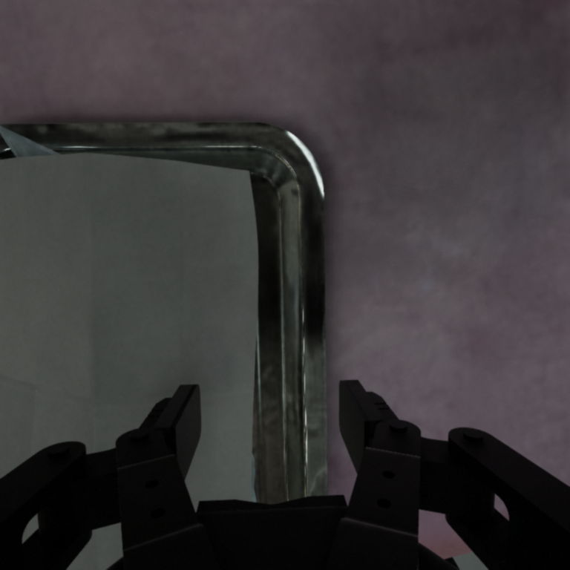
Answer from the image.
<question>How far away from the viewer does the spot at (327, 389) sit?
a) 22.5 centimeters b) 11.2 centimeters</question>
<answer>a) 22.5 centimeters</answer>
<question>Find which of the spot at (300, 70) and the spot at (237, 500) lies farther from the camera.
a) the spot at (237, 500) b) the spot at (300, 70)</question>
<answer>b) the spot at (300, 70)</answer>
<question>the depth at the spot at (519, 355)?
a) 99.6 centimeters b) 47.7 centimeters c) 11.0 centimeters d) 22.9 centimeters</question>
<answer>d) 22.9 centimeters</answer>
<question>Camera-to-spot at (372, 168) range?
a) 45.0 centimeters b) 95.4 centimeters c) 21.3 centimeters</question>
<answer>c) 21.3 centimeters</answer>
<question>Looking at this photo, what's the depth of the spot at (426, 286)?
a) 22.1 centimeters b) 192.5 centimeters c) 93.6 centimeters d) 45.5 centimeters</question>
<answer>a) 22.1 centimeters</answer>
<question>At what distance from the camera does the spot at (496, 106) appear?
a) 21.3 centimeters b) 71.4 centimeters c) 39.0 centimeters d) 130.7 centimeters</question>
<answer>a) 21.3 centimeters</answer>
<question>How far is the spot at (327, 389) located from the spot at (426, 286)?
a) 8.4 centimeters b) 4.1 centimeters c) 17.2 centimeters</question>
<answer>a) 8.4 centimeters</answer>
